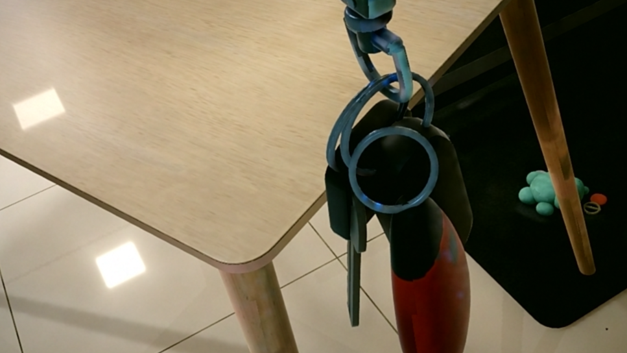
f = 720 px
**Question:** Need depth of the spot at [539, 160] from the camera. Measure in centimeters. Just the number.
**Answer:** 152

**Question:** At what distance from the camera does the spot at [581, 152] appear in centimeters? Just the number.
**Answer:** 151

**Question:** Work out how far the spot at [11, 197] is from the spot at [309, 249]. Measure in centimeters. Just the number.
**Answer:** 77

**Question:** Estimate the camera's range to the spot at [309, 249]. Measure in centimeters. Just the number.
**Answer:** 144

**Question:** Is the spot at [82, 211] or is the spot at [537, 78] the farther one from the camera?
**Answer:** spot at [82, 211]

**Question:** Which one is less deep in the scene, the spot at [307, 194] or the spot at [11, 197]?
**Answer:** spot at [307, 194]

**Question:** What is the direct line distance between the spot at [82, 211] and the spot at [307, 194] in centimeters? Just the number.
**Answer:** 130

**Question:** What is the distance between the spot at [539, 160] and the spot at [537, 78], measured point to point in centimeters? Just the number.
**Answer:** 56

